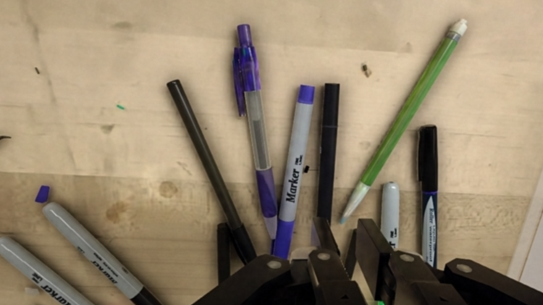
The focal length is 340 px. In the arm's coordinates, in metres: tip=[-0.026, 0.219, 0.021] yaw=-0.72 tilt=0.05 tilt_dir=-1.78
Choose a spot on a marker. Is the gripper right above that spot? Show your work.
Marker: pixel (298, 131)
Spot straight below the gripper: (322, 194)
Gap right in the picture ≈ -0.019 m
Gap up in the picture ≈ 0.042 m
Picture right, in the arm's axes = (cos(yaw), sin(yaw)) = (cos(-0.72), sin(-0.72)) = (0.752, -0.659)
Picture up, in the arm's axes = (-sin(yaw), cos(yaw)) = (0.659, 0.752)
Move = gap right * picture right + gap up * picture up = -0.019 * (0.752, -0.659) + 0.042 * (0.659, 0.752) = (0.013, 0.044) m
New position = tip + move = (-0.026, 0.219) + (0.013, 0.044) = (-0.013, 0.263) m
Distance to move = sqrt(0.013^2 + 0.044^2) = 0.046 m
Lined up (within 0.02 m)? 0.046 >= 0.02, so no
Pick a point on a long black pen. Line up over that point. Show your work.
Long black pen: pixel (327, 131)
Spot straight below the gripper: (322, 194)
Gap right in the picture ≈ 0.000 m
Gap up in the picture ≈ 0.043 m
Picture right, in the arm's axes = (cos(yaw), sin(yaw)) = (cos(-0.72), sin(-0.72)) = (0.752, -0.659)
Picture up, in the arm's axes = (-sin(yaw), cos(yaw)) = (0.659, 0.752)
Move = gap right * picture right + gap up * picture up = 0.000 * (0.752, -0.659) + 0.043 * (0.659, 0.752) = (0.028, 0.032) m
New position = tip + move = (-0.026, 0.219) + (0.028, 0.032) = (0.002, 0.251) m
Distance to move = sqrt(0.028^2 + 0.032^2) = 0.043 m
Lined up before moving (within 0.02 m)? 0.043 >= 0.02, so no
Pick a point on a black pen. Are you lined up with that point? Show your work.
Black pen: pixel (217, 182)
Spot straight below the gripper: (322, 194)
Gap right in the picture ≈ -0.070 m
Gap up in the picture ≈ 0.006 m
Picture right, in the arm's axes = (cos(yaw), sin(yaw)) = (cos(-0.72), sin(-0.72)) = (0.752, -0.659)
Picture up, in the arm's axes = (-sin(yaw), cos(yaw)) = (0.659, 0.752)
Move = gap right * picture right + gap up * picture up = -0.070 * (0.752, -0.659) + 0.006 * (0.659, 0.752) = (-0.049, 0.051) m
New position = tip + move = (-0.026, 0.219) + (-0.049, 0.051) = (-0.075, 0.270) m
Distance to move = sqrt((-0.049)^2 + 0.051^2) = 0.071 m
Lined up (within 0.02 m)? 0.071 >= 0.02, so no
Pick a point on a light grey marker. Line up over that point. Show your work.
Light grey marker: pixel (60, 219)
Spot straight below the gripper: (322, 194)
Gap right in the picture ≈ -0.173 m
Gap up in the picture ≈ -0.021 m
Picture right, in the arm's axes = (cos(yaw), sin(yaw)) = (cos(-0.72), sin(-0.72)) = (0.752, -0.659)
Picture up, in the arm's axes = (-sin(yaw), cos(yaw)) = (0.659, 0.752)
Move = gap right * picture right + gap up * picture up = -0.173 * (0.752, -0.659) + (-0.021) * (0.659, 0.752) = (-0.144, 0.098) m
New position = tip + move = (-0.026, 0.219) + (-0.144, 0.098) = (-0.170, 0.317) m
Distance to move = sqrt((-0.144)^2 + 0.098^2) = 0.174 m
Lined up before moving (within 0.02 m)? 0.174 >= 0.02, so no
